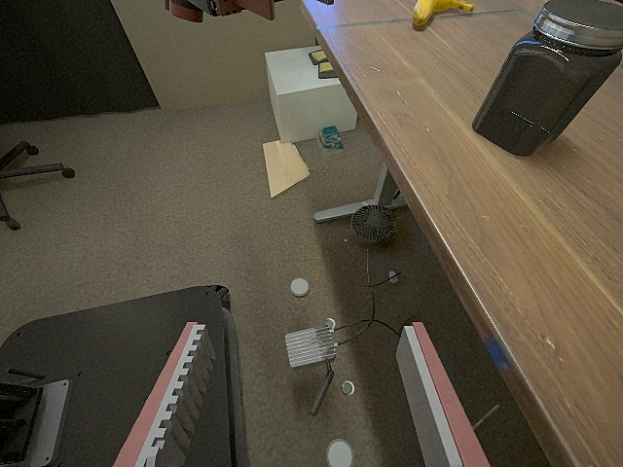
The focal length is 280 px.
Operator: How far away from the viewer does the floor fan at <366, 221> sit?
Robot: I'd estimate 1280 millimetres.
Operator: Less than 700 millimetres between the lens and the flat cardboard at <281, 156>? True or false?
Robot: False.
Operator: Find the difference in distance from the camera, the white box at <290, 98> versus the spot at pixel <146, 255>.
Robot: It's 231 millimetres farther away.
